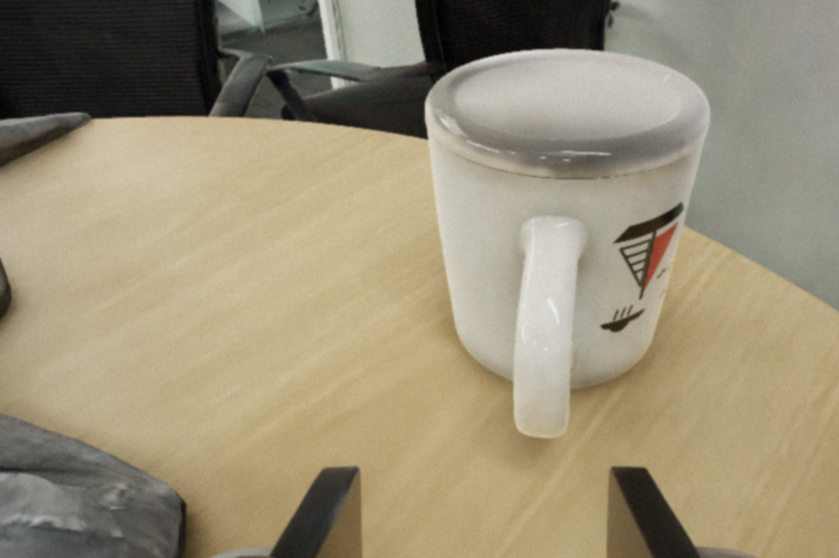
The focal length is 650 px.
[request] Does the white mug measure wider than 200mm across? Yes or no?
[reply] No.
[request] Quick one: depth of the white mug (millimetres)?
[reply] 187
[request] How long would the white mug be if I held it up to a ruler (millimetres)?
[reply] 132
